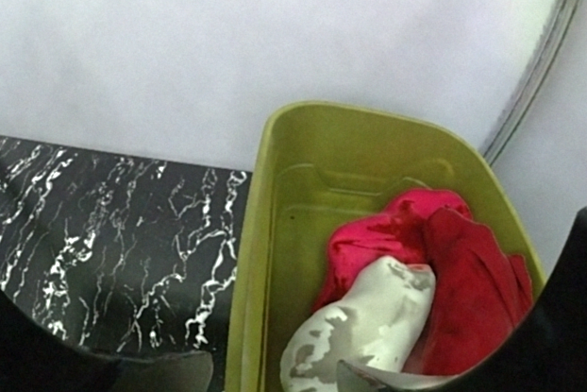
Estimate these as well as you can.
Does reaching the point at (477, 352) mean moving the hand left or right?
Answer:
right
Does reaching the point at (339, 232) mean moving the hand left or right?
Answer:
right
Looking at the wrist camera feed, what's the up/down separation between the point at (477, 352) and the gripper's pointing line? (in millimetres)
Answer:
down: 38
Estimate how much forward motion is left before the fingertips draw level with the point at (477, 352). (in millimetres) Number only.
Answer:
16
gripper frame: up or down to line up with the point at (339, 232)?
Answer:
down
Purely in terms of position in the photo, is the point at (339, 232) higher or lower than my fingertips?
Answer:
higher
